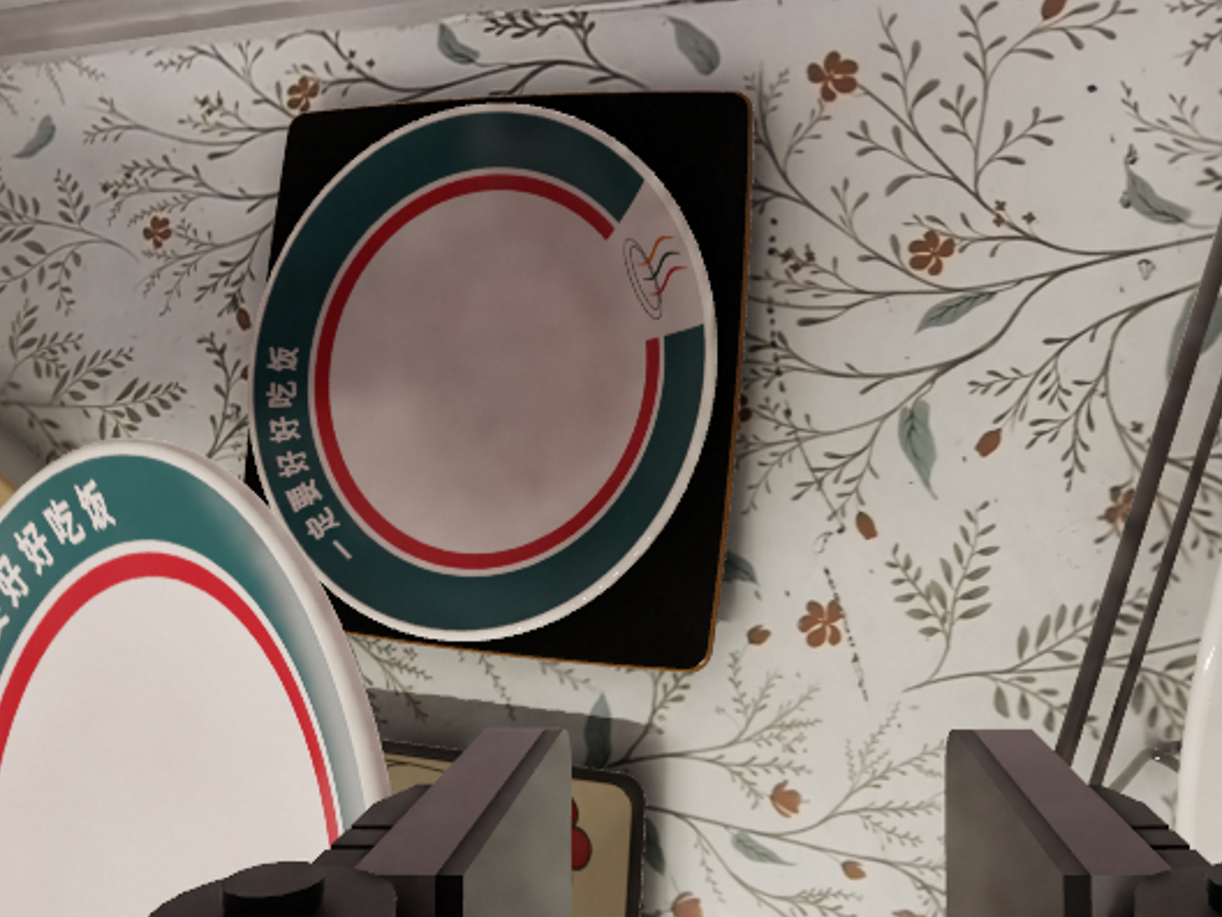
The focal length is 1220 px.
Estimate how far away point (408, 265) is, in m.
0.47
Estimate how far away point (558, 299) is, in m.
0.45
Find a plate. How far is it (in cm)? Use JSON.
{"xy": [514, 348], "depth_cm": 45.5}
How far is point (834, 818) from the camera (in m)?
0.41
